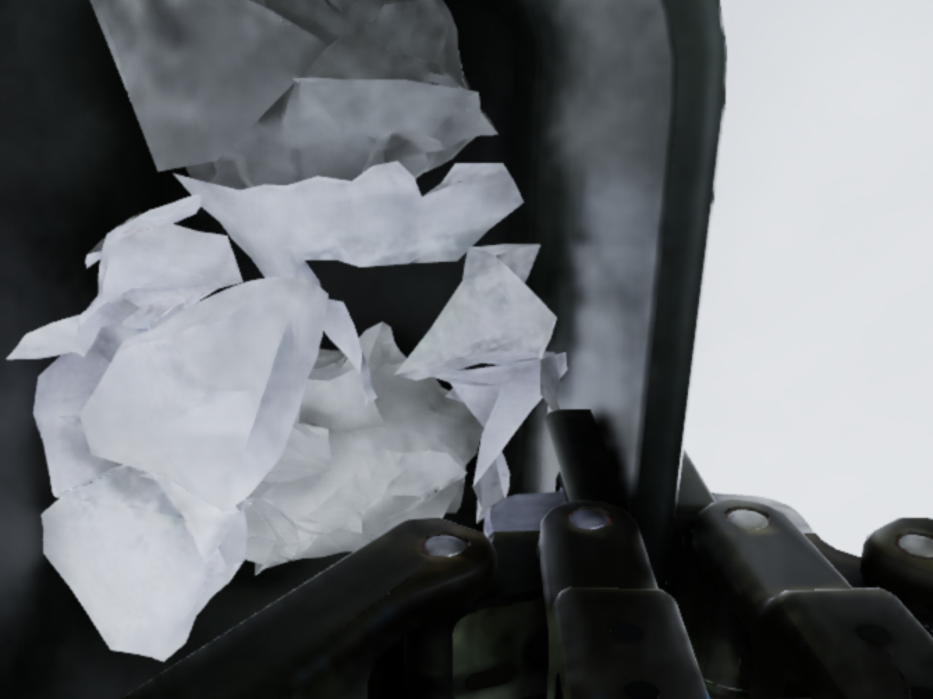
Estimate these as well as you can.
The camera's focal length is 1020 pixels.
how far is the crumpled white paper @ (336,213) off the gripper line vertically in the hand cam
up: 2.9 cm
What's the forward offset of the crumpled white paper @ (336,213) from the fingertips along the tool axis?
roughly 5.7 cm
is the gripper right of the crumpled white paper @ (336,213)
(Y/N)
Y
